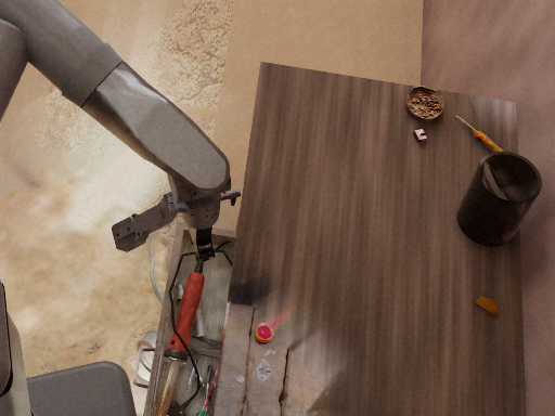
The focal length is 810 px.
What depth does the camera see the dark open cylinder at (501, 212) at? 138 centimetres.
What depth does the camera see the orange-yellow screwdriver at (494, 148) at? 157 centimetres.
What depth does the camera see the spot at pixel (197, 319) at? 143 centimetres.
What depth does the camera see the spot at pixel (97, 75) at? 104 centimetres.
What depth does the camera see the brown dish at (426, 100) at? 159 centimetres.
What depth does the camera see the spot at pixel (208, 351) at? 142 centimetres.
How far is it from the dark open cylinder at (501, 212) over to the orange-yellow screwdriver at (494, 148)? 23 centimetres.
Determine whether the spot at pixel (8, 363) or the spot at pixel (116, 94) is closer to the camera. The spot at pixel (8, 363).
